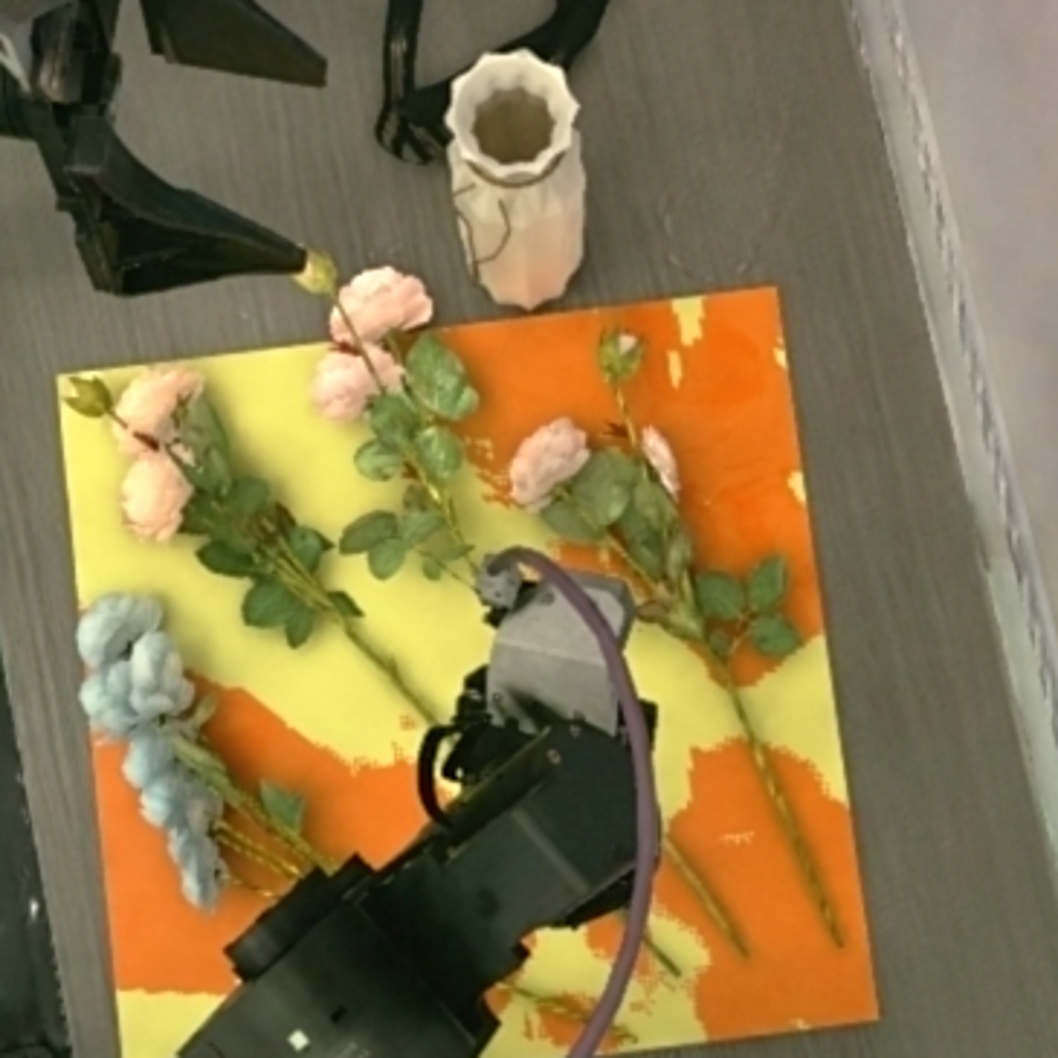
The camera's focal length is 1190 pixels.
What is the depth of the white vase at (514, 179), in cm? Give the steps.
Actual size: about 7.7 cm
Opposite edges: (452, 179), (585, 179)
Size in pixels = 585 - 452 = 133 px
Depth = focal length * actual size / size in pixels = 1190 * 7.7 / 133 = 68.9 cm
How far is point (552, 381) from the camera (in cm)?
86.4
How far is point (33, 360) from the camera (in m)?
0.869
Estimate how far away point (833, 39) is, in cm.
88.4
